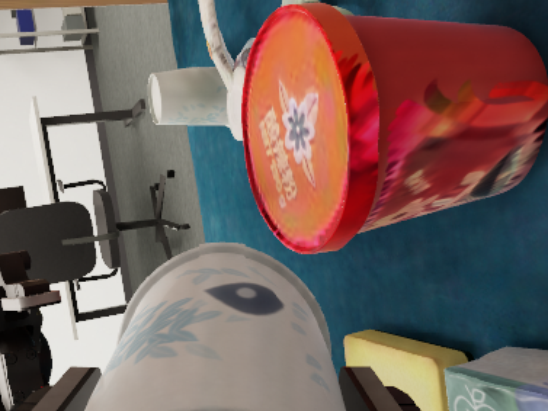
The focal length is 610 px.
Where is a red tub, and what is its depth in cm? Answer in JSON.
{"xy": [458, 100], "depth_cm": 26.7}
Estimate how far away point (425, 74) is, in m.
0.261
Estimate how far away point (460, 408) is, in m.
0.326
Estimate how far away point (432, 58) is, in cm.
26.5
